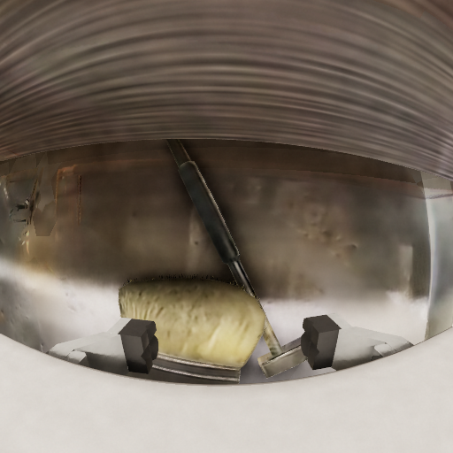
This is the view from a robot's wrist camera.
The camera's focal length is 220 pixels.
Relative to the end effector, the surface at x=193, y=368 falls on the left.
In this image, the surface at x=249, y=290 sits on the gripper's right.
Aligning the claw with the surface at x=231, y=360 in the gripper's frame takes 0.2 cm to the right and 3.5 cm down.
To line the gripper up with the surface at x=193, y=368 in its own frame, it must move 4.1 cm down.
